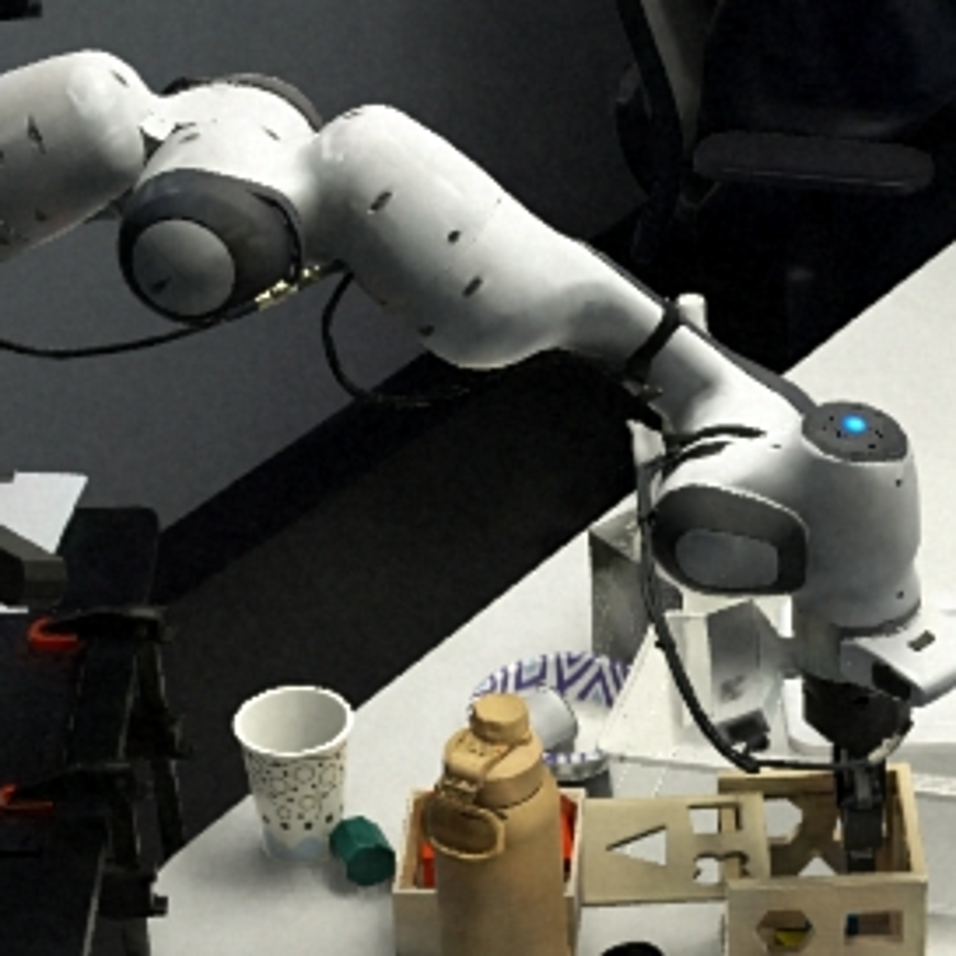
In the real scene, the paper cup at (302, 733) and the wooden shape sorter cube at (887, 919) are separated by 0.46 m, point to point.
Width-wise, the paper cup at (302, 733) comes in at 0.07 m.
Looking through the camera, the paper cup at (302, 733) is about 3.32 m away.
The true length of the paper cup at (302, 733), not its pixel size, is 0.14 m.
